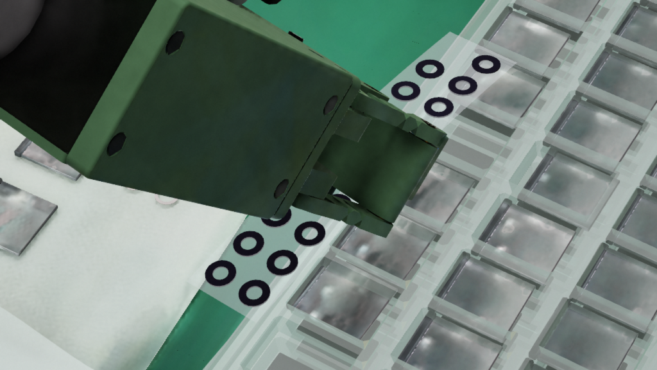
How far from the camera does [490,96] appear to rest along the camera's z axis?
2.121ft

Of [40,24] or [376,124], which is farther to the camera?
[376,124]

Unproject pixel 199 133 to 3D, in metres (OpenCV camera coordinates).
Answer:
(-0.027, -0.011, 0.369)

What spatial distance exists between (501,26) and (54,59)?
0.35 m

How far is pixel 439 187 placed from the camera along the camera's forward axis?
619 millimetres

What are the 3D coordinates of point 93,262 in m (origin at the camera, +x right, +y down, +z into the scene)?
(-0.086, 0.028, 0.639)

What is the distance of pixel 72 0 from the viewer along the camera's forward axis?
347mm

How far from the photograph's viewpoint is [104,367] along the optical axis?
61.1 centimetres

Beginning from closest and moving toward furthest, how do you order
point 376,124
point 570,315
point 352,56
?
point 376,124, point 570,315, point 352,56

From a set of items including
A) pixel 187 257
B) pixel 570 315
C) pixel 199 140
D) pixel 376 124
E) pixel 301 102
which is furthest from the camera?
pixel 187 257

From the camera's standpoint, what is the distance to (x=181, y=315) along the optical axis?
626mm

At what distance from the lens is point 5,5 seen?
33.9 cm

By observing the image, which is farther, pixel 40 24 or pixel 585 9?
pixel 585 9

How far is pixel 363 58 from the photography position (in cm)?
70.9

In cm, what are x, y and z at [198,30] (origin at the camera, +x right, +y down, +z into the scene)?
(-2.6, -3.0, 34.6)

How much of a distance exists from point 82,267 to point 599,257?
0.610 ft

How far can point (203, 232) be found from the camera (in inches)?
25.55

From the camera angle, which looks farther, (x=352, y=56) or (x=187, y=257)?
(x=352, y=56)

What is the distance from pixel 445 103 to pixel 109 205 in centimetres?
14.7

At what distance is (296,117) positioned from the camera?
40.2 centimetres

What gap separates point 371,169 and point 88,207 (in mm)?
206

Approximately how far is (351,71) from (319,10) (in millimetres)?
36
